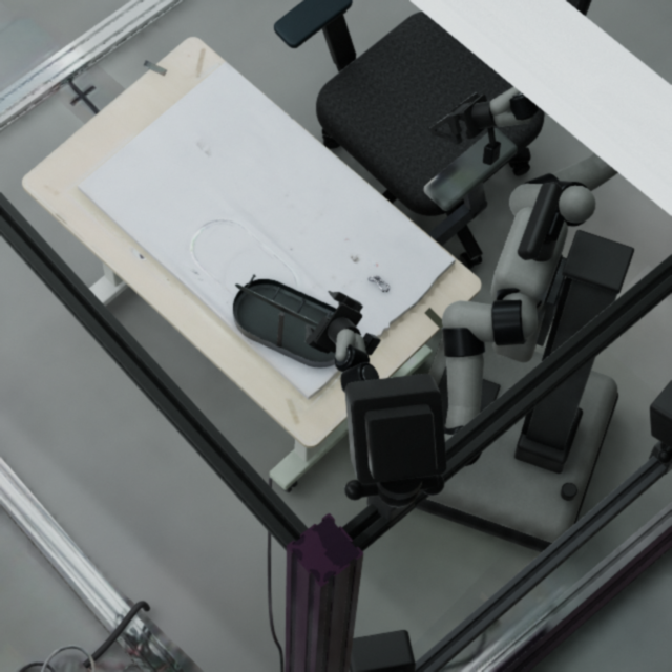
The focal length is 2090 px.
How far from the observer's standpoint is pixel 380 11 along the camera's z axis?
6.050 metres

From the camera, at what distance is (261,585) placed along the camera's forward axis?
5.340 metres

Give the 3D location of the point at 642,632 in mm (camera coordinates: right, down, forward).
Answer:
(778, 754, 5312)

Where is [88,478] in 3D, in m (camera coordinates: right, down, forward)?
(-0.645, 0.371, 5.448)

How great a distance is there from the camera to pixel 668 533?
536.1 cm

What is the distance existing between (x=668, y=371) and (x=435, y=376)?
681mm

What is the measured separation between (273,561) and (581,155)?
1.467 m

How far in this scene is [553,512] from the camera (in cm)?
522.0

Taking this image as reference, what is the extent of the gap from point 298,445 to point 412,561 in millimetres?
421

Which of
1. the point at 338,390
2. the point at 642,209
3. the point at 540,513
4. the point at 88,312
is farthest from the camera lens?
the point at 642,209

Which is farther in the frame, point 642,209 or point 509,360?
point 642,209

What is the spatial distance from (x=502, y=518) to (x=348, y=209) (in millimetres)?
871

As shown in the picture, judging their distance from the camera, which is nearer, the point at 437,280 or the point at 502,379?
the point at 437,280

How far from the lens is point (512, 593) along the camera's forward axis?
4.318 m

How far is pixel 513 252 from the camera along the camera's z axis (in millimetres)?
4407

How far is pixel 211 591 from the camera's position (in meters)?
5.331

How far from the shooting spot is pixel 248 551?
5376 mm

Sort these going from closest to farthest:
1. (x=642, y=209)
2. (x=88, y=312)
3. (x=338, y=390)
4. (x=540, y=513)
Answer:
(x=88, y=312) < (x=338, y=390) < (x=540, y=513) < (x=642, y=209)

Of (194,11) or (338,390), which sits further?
(194,11)

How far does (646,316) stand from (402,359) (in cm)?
101.3

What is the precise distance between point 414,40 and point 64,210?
3.522 feet

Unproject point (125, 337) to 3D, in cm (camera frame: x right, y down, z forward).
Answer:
(-32.1, 0.2, 318.4)

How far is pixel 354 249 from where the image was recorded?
16.496ft
